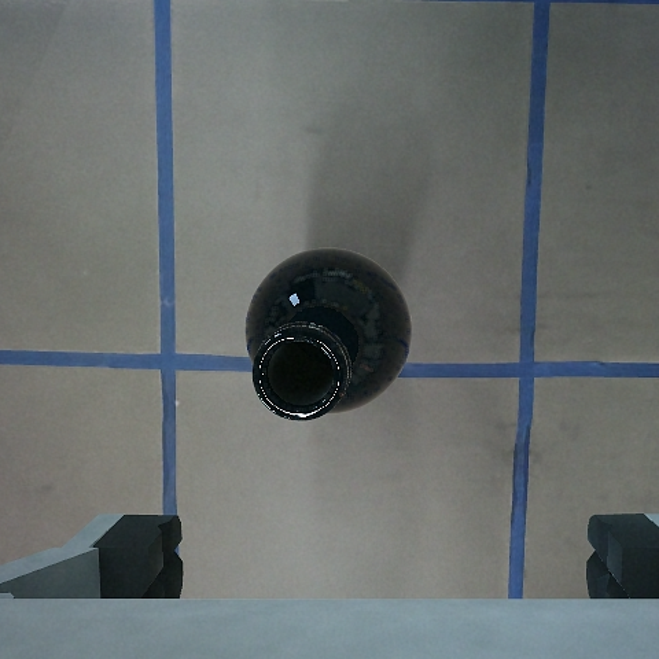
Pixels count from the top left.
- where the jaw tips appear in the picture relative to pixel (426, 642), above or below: Above.
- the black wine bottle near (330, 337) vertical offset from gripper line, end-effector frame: Up 3.5 centimeters.
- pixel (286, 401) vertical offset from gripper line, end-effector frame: Up 1.6 centimeters.
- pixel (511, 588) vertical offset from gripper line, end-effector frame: Down 17.3 centimeters.
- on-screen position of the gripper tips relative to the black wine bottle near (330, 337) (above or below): Below.
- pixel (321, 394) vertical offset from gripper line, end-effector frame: Up 1.7 centimeters.
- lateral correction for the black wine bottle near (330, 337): Left.
